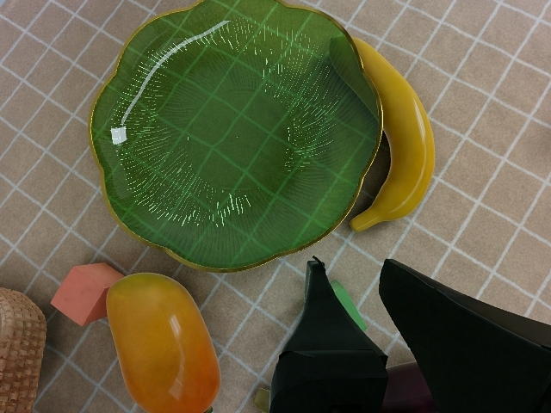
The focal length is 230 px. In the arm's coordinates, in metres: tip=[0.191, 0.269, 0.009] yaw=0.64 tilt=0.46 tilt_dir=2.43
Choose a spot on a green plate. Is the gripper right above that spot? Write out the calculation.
Green plate: pixel (292, 107)
Where the gripper would land: (323, 255)
Offset right in the picture ≈ -0.028 m
Offset up in the picture ≈ 0.144 m
Picture right, in the arm's axes = (cos(yaw), sin(yaw)) = (cos(0.64), sin(0.64)) = (0.802, 0.597)
Picture up, in the arm's axes = (-sin(yaw), cos(yaw)) = (-0.597, 0.802)
Move = offset right * picture right + offset up * picture up = -0.028 * (0.802, 0.597) + 0.144 * (-0.597, 0.802) = (-0.108, 0.099) m
Target = tip + move = (0.191, 0.269) + (-0.108, 0.099) = (0.083, 0.368) m
Distance to move = sqrt((-0.108)^2 + 0.099^2) = 0.147 m
Lined up (within 0.02 m)? 0.147 >= 0.02, so no
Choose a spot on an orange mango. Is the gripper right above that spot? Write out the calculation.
Orange mango: pixel (176, 352)
Where the gripper would land: (323, 255)
Offset right in the picture ≈ -0.110 m
Offset up in the picture ≈ -0.062 m
Picture right, in the arm's axes = (cos(yaw), sin(yaw)) = (cos(0.64), sin(0.64)) = (0.802, 0.597)
Picture up, in the arm's axes = (-sin(yaw), cos(yaw)) = (-0.597, 0.802)
Move = offset right * picture right + offset up * picture up = -0.110 * (0.802, 0.597) + (-0.062) * (-0.597, 0.802) = (-0.051, -0.115) m
Target = tip + move = (0.191, 0.269) + (-0.051, -0.115) = (0.140, 0.154) m
Distance to move = sqrt((-0.051)^2 + (-0.115)^2) = 0.126 m
Lined up (within 0.02 m)? 0.126 >= 0.02, so no
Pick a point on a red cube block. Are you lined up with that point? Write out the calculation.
Red cube block: pixel (85, 290)
Where the gripper would land: (323, 255)
Offset right in the picture ≈ -0.197 m
Offset up in the picture ≈ -0.025 m
Picture right, in the arm's axes = (cos(yaw), sin(yaw)) = (cos(0.64), sin(0.64)) = (0.802, 0.597)
Picture up, in the arm's axes = (-sin(yaw), cos(yaw)) = (-0.597, 0.802)
Move = offset right * picture right + offset up * picture up = -0.197 * (0.802, 0.597) + (-0.025) * (-0.597, 0.802) = (-0.143, -0.138) m
Target = tip + move = (0.191, 0.269) + (-0.143, -0.138) = (0.048, 0.131) m
Distance to move = sqrt((-0.143)^2 + (-0.138)^2) = 0.199 m
Lined up (within 0.02 m)? 0.199 >= 0.02, so no
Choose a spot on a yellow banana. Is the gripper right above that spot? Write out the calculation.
Yellow banana: pixel (399, 128)
Where the gripper would land: (323, 255)
Offset right in the picture ≈ 0.059 m
Offset up in the picture ≈ 0.107 m
Picture right, in the arm's axes = (cos(yaw), sin(yaw)) = (cos(0.64), sin(0.64)) = (0.802, 0.597)
Picture up, in the arm's axes = (-sin(yaw), cos(yaw)) = (-0.597, 0.802)
Move = offset right * picture right + offset up * picture up = 0.059 * (0.802, 0.597) + 0.107 * (-0.597, 0.802) = (-0.017, 0.121) m
Target = tip + move = (0.191, 0.269) + (-0.017, 0.121) = (0.174, 0.390) m
Distance to move = sqrt((-0.017)^2 + 0.121^2) = 0.122 m
Lined up (within 0.02 m)? 0.122 >= 0.02, so no
